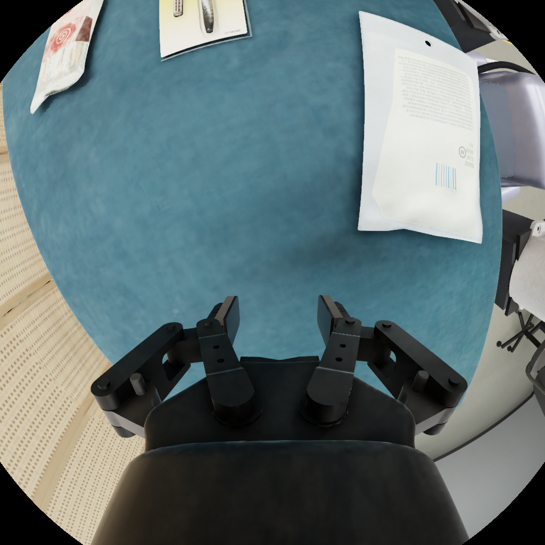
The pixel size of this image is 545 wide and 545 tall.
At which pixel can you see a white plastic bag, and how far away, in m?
(406, 185), 0.183 m

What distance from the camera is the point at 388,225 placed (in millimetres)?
209

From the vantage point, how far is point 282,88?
0.555 feet

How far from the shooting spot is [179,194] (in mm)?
215

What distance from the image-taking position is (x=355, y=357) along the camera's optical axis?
72 mm

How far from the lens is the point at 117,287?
26.5cm

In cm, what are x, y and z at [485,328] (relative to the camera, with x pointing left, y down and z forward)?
(-40.3, 10.6, 28.9)

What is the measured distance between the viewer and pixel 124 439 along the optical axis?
75.5cm

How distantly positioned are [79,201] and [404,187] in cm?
38.1

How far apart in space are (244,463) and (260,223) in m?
0.220

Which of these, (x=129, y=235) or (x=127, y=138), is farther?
(x=129, y=235)

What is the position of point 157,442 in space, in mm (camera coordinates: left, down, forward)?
(30, 45, 43)

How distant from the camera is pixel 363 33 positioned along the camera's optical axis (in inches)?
4.93

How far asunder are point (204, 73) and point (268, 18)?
0.094m

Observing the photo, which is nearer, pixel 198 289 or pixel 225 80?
pixel 225 80

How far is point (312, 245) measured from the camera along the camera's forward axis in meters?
0.236

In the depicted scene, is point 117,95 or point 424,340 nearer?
point 117,95

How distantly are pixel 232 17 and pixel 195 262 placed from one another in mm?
282
